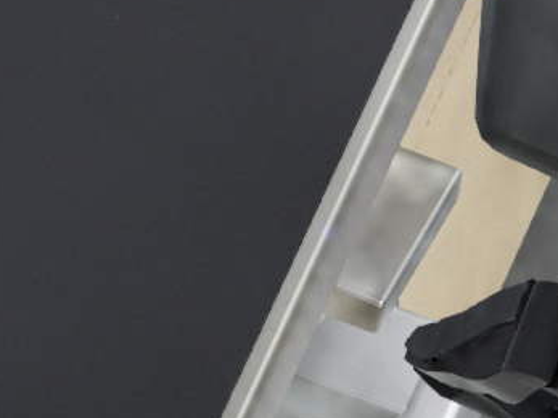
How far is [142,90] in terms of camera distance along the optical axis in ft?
4.163

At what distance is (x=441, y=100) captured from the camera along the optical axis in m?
1.813

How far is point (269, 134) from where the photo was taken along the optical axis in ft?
4.146

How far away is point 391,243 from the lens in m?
1.360

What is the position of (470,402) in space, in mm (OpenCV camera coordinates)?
(36, 37, 1175)

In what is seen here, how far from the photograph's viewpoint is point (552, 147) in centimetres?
101.2

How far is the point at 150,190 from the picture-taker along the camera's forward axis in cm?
126.0

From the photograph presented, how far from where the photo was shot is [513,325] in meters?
1.121

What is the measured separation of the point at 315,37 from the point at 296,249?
47mm

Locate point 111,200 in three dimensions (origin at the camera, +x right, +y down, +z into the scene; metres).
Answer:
(-0.034, -0.002, 1.260)

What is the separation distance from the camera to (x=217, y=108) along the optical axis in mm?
1267

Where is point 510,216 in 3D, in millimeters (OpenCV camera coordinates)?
(74, 2, 2003)

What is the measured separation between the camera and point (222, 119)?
1.266 meters
